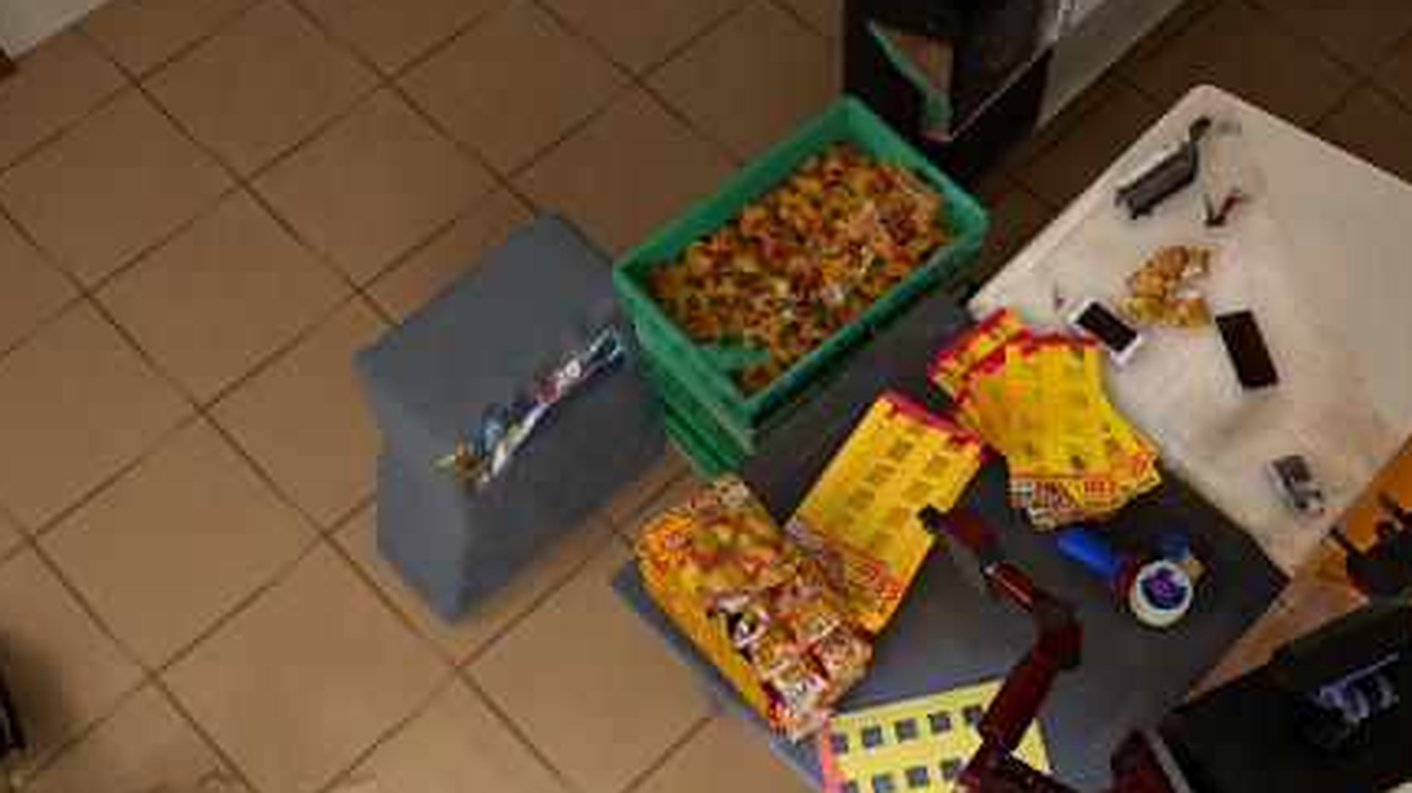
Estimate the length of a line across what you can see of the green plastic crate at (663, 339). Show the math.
Actual span ≈ 64.2 cm
Opposite edges: (665, 370), (936, 169)
Span in pixels = √((936 − 665)² + (370 − 169)²) = 337 px
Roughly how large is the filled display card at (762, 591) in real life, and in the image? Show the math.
Actual span ≈ 36.1 cm
Opposite edges: (691, 496), (831, 683)
Span in pixels = √((831 − 691)² + (683 − 496)²) = 234 px
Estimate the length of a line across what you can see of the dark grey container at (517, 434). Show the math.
Actual span ≈ 58.2 cm
Opposite edges: (418, 311), (586, 520)
Span in pixels = √((586 − 418)² + (520 − 311)²) = 268 px
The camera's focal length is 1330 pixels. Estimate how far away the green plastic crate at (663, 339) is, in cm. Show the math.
Depth = focal length × actual span / span in pixels = 1330 × 64.2 / 337 = 253.4 cm
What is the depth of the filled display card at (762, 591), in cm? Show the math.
Depth = focal length × actual span / span in pixels = 1330 × 36.1 / 234 = 205.2 cm
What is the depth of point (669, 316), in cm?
246.6
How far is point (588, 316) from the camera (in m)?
2.61
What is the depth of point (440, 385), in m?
2.54
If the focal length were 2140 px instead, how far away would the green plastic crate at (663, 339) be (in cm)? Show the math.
Depth = focal length × actual span / span in pixels = 2140 × 64.2 / 337 = 407.7 cm
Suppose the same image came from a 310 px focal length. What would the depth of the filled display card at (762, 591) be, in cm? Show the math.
Depth = focal length × actual span / span in pixels = 310 × 36.1 / 234 = 47.8 cm
